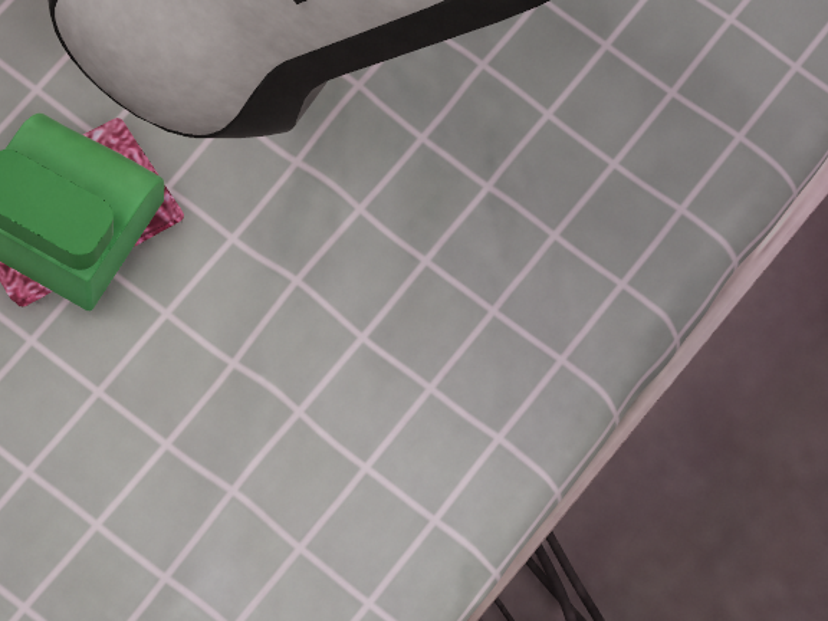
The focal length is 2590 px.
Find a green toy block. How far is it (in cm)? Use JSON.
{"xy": [75, 191], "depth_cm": 110.6}
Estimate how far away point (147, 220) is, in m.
1.16
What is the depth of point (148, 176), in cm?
113.7
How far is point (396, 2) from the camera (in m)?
0.70
